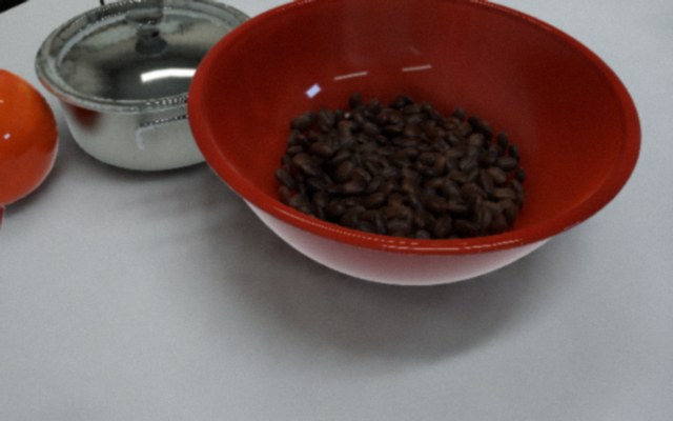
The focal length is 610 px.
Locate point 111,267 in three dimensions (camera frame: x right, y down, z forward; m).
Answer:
(-0.086, 0.022, 0.235)

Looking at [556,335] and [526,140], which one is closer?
[556,335]

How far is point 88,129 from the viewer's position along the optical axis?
0.854ft

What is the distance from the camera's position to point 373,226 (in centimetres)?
22.8

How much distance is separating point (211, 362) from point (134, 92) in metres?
0.12

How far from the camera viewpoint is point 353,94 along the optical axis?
28.3 cm

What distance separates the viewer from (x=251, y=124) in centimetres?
25.7

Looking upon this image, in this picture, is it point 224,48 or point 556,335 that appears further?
point 224,48

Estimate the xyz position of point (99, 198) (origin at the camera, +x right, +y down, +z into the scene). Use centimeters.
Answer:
(-10.1, -0.5, 26.2)

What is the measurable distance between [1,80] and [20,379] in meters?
0.12

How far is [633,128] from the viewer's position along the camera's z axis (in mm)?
208

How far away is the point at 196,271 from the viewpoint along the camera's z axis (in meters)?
0.23

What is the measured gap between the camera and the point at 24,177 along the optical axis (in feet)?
0.80

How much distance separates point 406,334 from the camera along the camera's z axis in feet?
0.71

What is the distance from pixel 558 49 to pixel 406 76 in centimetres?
7.1

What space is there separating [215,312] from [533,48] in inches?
6.78

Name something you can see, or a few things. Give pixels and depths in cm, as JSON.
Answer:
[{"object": "silver low pot", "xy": [160, 142], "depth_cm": 25.9}, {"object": "beans", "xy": [382, 128], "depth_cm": 27.1}]

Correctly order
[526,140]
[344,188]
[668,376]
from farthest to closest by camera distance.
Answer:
1. [526,140]
2. [344,188]
3. [668,376]
